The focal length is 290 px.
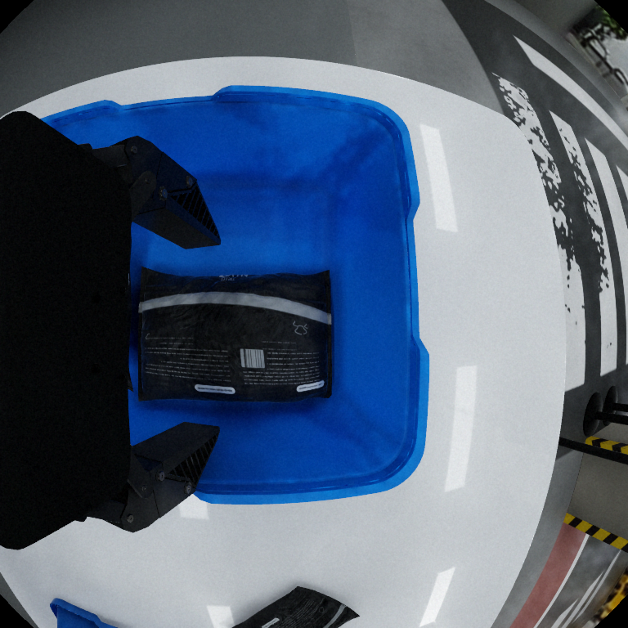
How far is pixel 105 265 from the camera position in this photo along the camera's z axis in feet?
0.180

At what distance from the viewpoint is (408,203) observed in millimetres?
152

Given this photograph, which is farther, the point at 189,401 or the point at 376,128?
the point at 189,401

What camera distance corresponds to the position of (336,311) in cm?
20.9

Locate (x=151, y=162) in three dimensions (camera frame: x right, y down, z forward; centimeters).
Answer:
(-6.1, -5.7, 8.6)

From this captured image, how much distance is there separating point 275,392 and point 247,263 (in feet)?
0.309

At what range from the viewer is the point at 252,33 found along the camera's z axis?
1011 mm

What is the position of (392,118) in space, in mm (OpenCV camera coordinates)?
(50, -126, 153)

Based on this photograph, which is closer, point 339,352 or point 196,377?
point 196,377

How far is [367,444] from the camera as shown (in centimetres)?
16.1

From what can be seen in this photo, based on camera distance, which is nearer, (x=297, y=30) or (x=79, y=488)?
(x=79, y=488)

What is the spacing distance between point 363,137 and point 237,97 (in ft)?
0.289

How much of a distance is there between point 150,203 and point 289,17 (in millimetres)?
1964

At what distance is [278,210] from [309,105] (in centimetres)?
8.4

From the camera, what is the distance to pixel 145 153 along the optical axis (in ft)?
0.268

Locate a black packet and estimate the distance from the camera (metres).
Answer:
[200, 333], 0.158 metres

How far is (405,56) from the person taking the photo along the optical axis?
117.2 cm

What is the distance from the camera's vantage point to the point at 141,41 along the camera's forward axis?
896 mm
